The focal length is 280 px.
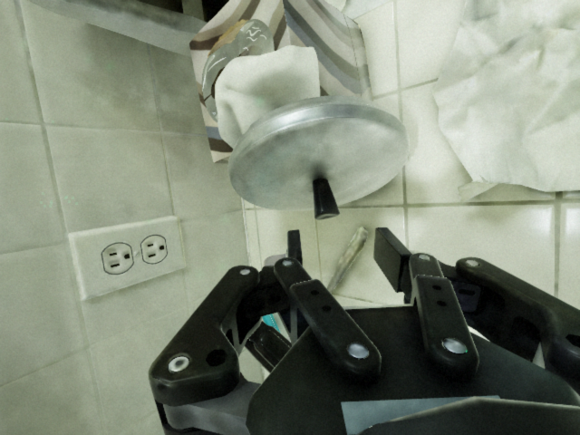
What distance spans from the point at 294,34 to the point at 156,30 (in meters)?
0.17

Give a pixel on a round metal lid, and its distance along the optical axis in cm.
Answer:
(317, 173), 23.0 cm

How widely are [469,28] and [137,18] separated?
0.920 feet

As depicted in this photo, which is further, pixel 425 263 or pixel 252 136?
pixel 252 136

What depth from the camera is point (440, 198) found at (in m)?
0.26

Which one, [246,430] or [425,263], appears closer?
[246,430]

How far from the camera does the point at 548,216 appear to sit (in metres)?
0.21

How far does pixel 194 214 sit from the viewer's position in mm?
375

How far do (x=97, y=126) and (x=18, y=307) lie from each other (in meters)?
0.18

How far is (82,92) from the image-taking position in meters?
0.28

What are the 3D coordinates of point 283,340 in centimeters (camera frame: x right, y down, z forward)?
(-0.6, 10.3, 23.5)

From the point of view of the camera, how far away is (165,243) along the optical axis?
338mm

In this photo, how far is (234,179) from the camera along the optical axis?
0.761ft

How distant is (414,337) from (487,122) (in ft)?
0.68

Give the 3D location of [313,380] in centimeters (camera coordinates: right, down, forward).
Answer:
(0.6, 4.3, 7.3)

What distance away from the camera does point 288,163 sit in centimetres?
21.2

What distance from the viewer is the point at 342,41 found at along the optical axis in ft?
0.77

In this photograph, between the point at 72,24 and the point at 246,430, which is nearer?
the point at 246,430
